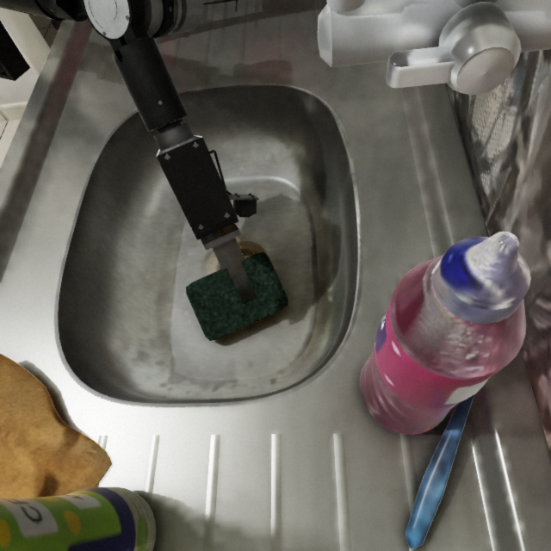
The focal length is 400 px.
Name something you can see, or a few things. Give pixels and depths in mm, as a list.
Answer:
- pink detergent bottle (410, 383): 212 mm

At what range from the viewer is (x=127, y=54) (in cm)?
36.2

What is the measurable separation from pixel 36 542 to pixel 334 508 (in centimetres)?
19.5

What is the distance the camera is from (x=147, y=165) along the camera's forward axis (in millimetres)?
574

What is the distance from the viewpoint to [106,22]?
14.47 inches

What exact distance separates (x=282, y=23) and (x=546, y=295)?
50.9cm

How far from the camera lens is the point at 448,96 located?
17.41 inches

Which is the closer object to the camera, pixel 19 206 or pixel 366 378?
pixel 366 378

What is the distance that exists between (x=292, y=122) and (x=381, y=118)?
130 mm

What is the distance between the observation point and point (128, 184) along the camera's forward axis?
1.800ft

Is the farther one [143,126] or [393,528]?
[143,126]

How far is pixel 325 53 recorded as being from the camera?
0.703 feet

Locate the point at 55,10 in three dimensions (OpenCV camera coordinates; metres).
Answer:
(-0.228, -0.274, 0.419)

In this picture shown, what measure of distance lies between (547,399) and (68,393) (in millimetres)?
384

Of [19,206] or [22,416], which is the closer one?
[22,416]

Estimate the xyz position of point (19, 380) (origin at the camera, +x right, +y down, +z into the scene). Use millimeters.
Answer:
(-222, 91, 351)

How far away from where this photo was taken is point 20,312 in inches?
16.12

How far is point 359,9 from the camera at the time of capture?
20.1cm
